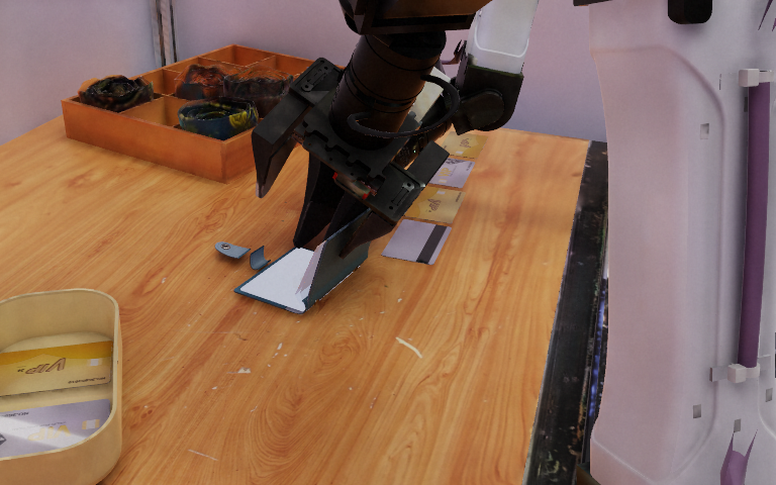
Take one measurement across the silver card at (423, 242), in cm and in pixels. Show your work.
Real size ≈ 5.3 cm
Opposite edges: (392, 237), (442, 246)
Size in pixels = sqrt((442 - 392)^2 + (246 - 237)^2) = 51 px
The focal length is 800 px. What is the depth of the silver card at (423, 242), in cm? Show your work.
Depth = focal length * real size / size in pixels = 800 * 5.3 / 51 = 83.1 cm
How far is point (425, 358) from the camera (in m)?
0.653
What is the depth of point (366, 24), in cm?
51.5
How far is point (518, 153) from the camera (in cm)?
105.7
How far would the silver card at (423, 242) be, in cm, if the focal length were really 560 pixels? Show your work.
Depth = focal length * real size / size in pixels = 560 * 5.3 / 51 = 58.2 cm
